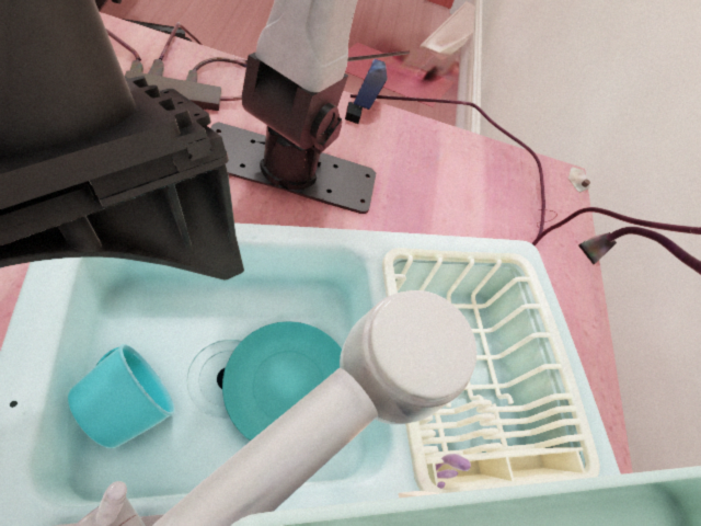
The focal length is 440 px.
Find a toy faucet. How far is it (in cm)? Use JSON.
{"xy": [382, 356], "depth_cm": 12.3}
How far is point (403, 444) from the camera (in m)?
0.283
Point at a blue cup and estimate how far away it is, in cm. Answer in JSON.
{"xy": [124, 406], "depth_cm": 26.2}
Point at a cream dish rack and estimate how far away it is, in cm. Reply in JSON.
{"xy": [487, 470], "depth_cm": 31.0}
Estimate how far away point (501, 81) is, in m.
1.445
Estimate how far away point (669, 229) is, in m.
0.339
